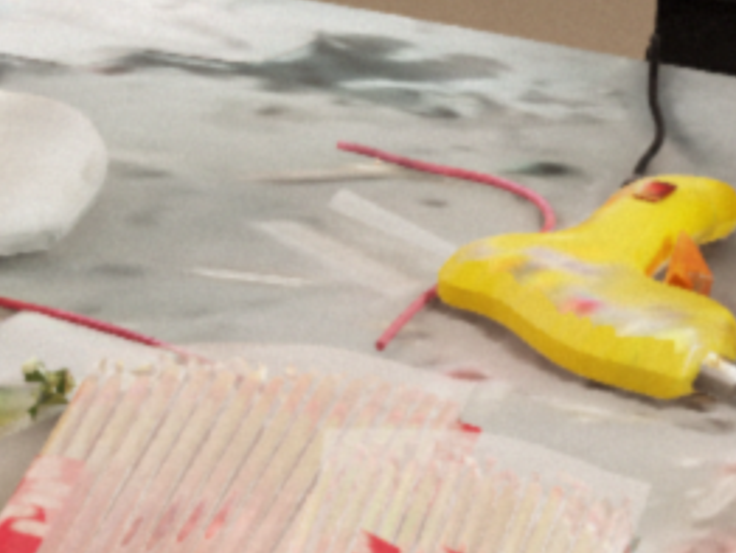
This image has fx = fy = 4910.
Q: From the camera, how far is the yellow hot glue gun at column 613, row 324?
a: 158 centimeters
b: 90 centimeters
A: a
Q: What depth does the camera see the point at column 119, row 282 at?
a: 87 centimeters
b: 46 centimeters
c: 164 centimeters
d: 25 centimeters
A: c
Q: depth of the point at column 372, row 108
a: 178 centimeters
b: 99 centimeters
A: a
